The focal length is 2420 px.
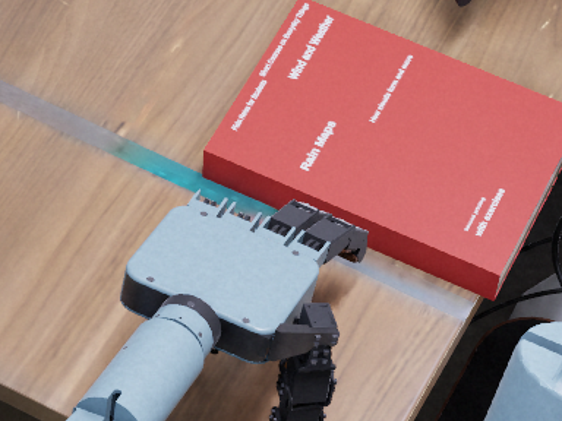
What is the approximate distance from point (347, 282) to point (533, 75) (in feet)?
0.81

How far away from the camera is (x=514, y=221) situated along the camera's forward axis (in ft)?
5.76

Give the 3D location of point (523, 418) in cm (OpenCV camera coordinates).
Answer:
(12.7, 10.9, 126.2)

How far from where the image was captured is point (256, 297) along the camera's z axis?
153.9 centimetres

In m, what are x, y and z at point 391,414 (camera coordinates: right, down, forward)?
(0.078, 0.143, 1.696)

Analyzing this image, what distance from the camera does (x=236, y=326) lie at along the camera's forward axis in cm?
151.9

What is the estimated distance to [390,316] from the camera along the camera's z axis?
174.3cm

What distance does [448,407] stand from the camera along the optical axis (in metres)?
2.40

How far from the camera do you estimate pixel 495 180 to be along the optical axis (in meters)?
1.77

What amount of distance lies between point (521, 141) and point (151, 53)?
11.65 inches

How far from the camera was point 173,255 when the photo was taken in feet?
5.10

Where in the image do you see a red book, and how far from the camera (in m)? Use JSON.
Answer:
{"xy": [422, 120], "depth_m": 1.803}

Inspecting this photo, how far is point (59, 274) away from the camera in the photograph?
1.75 metres

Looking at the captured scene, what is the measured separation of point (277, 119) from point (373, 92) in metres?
0.08

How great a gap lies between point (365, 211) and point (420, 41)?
0.645 ft
